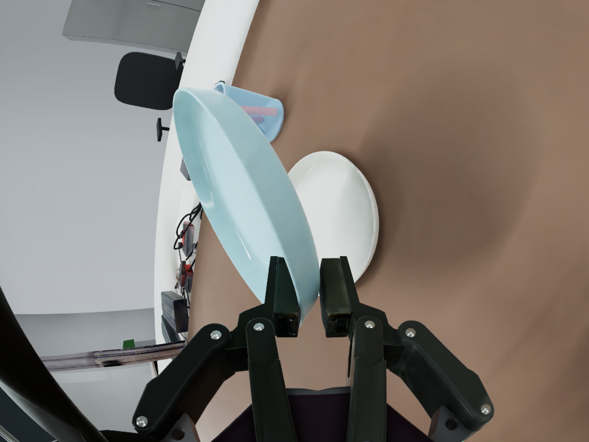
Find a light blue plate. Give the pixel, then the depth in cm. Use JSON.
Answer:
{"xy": [263, 207], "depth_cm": 10.6}

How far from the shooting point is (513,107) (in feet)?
0.556

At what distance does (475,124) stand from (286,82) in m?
0.330

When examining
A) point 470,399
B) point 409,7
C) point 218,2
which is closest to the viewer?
point 470,399

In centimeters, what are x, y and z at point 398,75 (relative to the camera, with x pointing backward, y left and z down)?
(-26.4, -11.8, -16.5)

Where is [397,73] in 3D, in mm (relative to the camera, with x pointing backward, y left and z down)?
(-265, -117, -167)

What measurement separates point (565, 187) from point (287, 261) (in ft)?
0.733

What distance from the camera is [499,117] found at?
0.597 feet

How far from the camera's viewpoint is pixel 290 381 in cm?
42.3

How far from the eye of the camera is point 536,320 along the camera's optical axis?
0.154 metres

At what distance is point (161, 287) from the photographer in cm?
134.5

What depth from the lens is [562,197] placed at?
141mm

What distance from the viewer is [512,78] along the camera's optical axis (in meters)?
0.165

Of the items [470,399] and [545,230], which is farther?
[545,230]

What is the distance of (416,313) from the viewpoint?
252 mm

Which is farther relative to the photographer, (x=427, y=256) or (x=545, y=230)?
(x=427, y=256)

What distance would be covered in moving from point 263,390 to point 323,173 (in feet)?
1.016

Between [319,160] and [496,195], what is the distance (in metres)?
0.226
